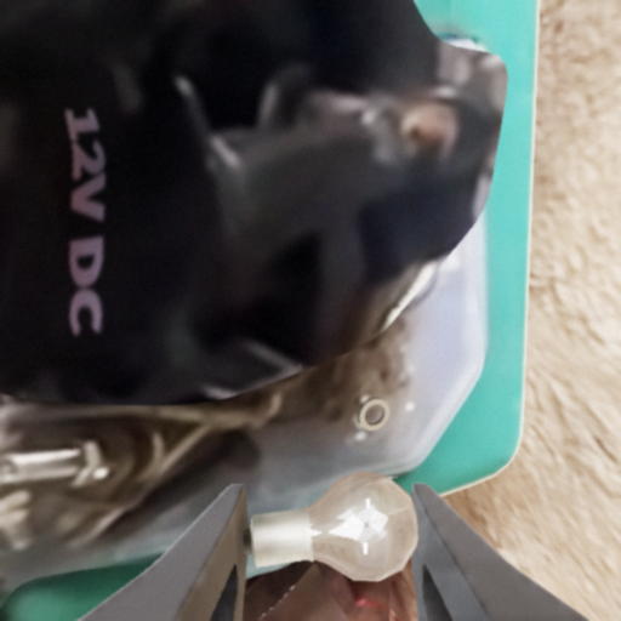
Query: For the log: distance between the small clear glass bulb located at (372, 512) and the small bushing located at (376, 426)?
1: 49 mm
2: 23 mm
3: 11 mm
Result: 1
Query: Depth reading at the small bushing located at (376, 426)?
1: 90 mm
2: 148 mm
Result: 2
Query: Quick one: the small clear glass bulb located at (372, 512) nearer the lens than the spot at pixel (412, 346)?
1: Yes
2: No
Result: 1
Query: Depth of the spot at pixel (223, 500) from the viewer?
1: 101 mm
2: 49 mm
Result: 1
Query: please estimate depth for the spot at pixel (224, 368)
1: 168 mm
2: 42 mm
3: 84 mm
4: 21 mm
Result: 3
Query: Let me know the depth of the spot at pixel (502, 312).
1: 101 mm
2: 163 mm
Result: 2
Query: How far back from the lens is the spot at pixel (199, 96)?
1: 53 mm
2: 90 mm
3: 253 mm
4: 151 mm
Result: 2
